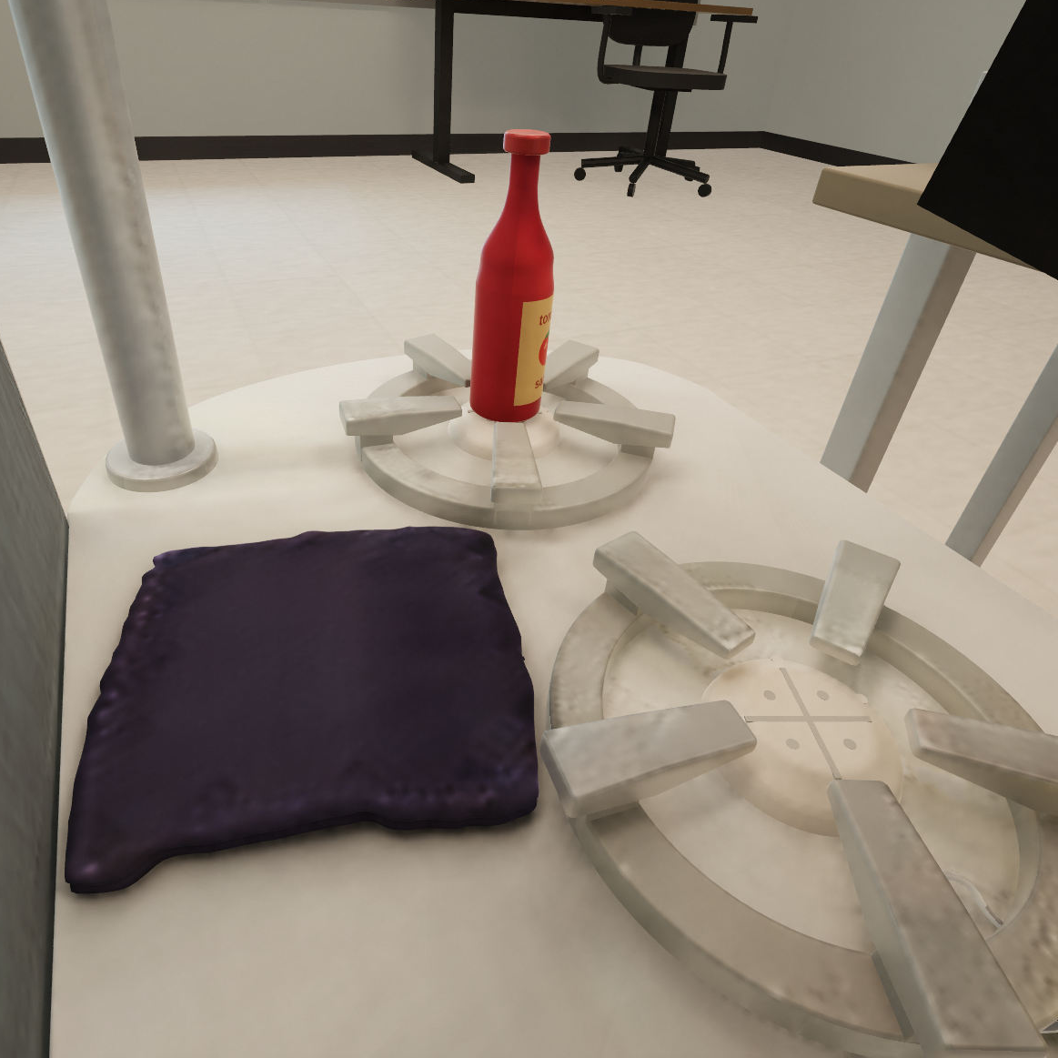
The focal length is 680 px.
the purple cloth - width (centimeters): 11.2
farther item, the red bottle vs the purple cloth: red bottle
